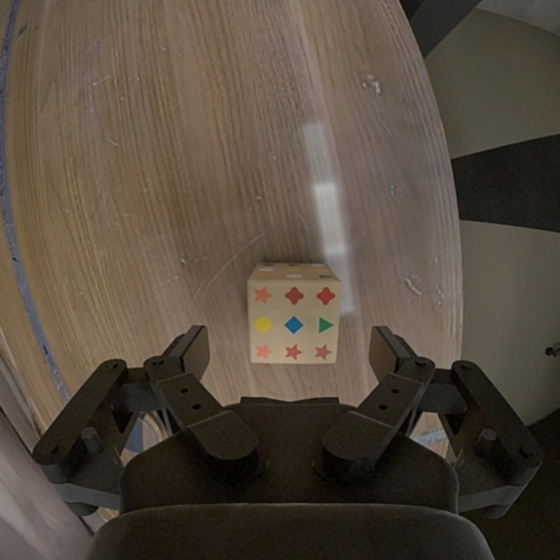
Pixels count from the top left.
Work out how far the gripper fingertips are from the multicoloured puzzle cube. I need it in m. A rough figure will do. Digits only.
0.03

TCP to the surface at 7,323, side/vertical/depth components, in m? A rough figure will do. Digits only. Positive means right and up and forward.
-0.36, -0.05, +0.08

What depth would a depth sensor at the camera report for the surface at 381,217, in m? A rough figure will do. Digits only.
0.22

For the gripper to line up with the surface at 381,217, what vertical move in the end effector's frame is needed, in m? A rough figure will do. Digits only. Count up as positive.
+0.06

